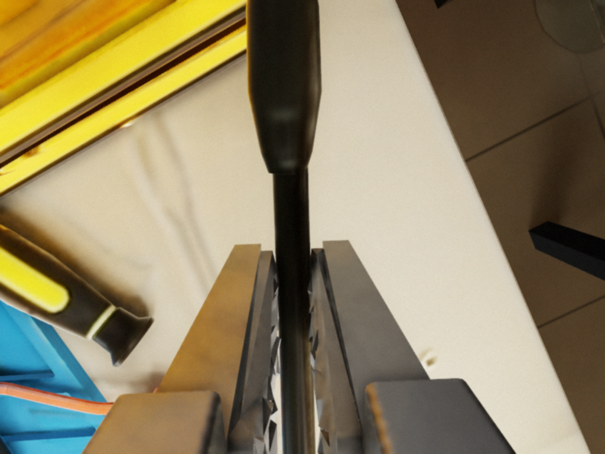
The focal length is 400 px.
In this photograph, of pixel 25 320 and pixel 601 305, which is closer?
pixel 25 320

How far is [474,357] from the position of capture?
144 mm

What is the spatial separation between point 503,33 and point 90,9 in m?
0.93

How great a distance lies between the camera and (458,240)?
0.13 metres

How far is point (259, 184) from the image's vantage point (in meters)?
0.13

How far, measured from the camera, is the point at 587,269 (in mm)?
757

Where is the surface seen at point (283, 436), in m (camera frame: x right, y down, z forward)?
(-0.003, 0.036, 0.070)

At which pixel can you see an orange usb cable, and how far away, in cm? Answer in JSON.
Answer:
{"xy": [40, 396], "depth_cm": 13.2}

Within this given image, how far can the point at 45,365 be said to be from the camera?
0.14 meters

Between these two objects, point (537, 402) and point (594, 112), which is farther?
point (594, 112)

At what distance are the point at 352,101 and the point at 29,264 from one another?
4.17 inches

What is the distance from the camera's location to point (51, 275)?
0.12 metres

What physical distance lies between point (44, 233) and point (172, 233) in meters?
0.04

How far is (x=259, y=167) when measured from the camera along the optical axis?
0.13 m

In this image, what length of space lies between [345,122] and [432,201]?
0.04 m

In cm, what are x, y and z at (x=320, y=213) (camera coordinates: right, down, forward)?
(0.6, -0.5, 13.1)

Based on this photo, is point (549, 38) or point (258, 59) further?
point (549, 38)

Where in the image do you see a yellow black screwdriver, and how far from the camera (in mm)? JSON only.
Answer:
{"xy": [39, 297], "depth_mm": 115}

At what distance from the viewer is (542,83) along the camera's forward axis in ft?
2.78
